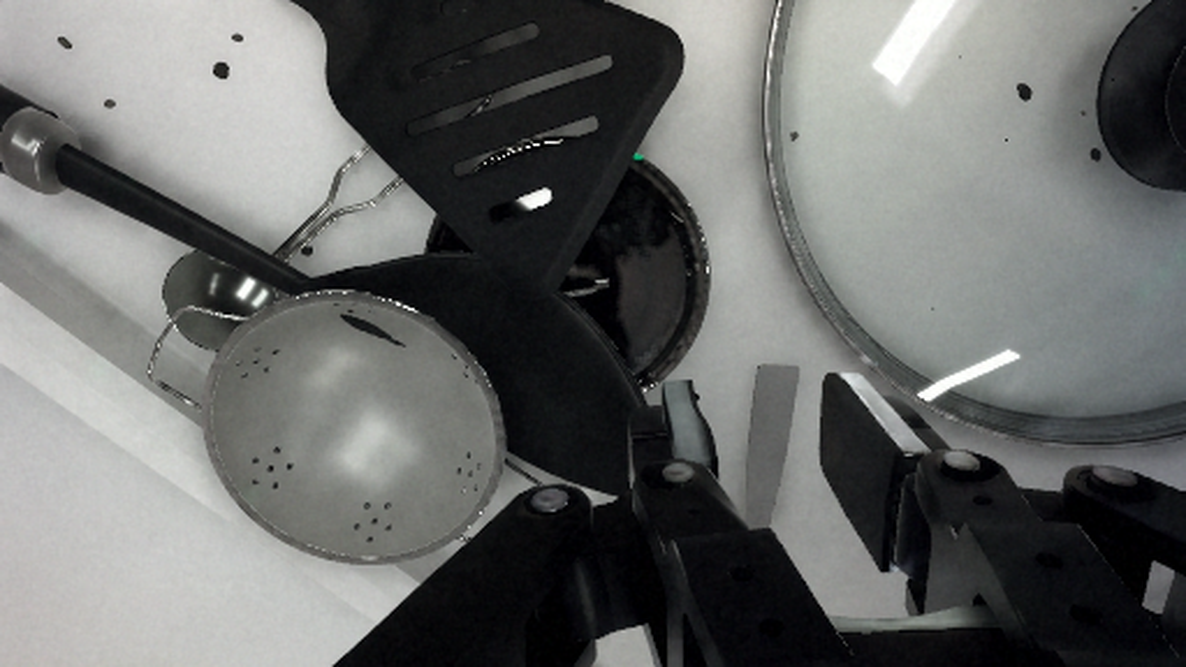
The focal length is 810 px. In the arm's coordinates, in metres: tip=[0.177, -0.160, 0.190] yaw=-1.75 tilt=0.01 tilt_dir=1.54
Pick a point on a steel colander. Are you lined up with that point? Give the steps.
Steel colander: pixel (320, 376)
Spot straight below the gripper: (688, 279)
Gap right in the image ~ -0.131 m
Gap up in the image ~ -0.030 m
Image right, in the arm's axes = (cos(yaw), sin(yaw)) = (cos(-1.75), sin(-1.75)) = (-0.178, -0.984)
Image up, in the arm's axes = (-sin(yaw), cos(yaw)) = (0.984, -0.178)
Move = gap right * image right + gap up * image up = -0.131 * (-0.178, -0.984) + (-0.030) * (0.984, -0.178) = (-0.006, 0.134) m
New position = tip + move = (0.177, -0.160) + (-0.006, 0.134) = (0.171, -0.026) m
Length of the move = sqrt((-0.006)**2 + 0.134**2) = 0.134 m
Lined up (within 0.02 m)? 0.134 >= 0.02, so no
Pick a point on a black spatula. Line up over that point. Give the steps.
Black spatula: pixel (591, 174)
Spot straight below the gripper: (688, 279)
Gap right in the image ~ -0.031 m
Gap up in the image ~ 0.042 m
Image right, in the arm's axes = (cos(yaw), sin(yaw)) = (cos(-1.75), sin(-1.75)) = (-0.178, -0.984)
Image up, in the arm's axes = (-sin(yaw), cos(yaw)) = (0.984, -0.178)
Move = gap right * image right + gap up * image up = -0.031 * (-0.178, -0.984) + 0.042 * (0.984, -0.178) = (0.047, 0.023) m
New position = tip + move = (0.177, -0.160) + (0.047, 0.023) = (0.224, -0.137) m
Length of the move = sqrt(0.047**2 + 0.023**2) = 0.052 m
Lined up before the move (within 0.02 m)? 0.052 >= 0.02, so no
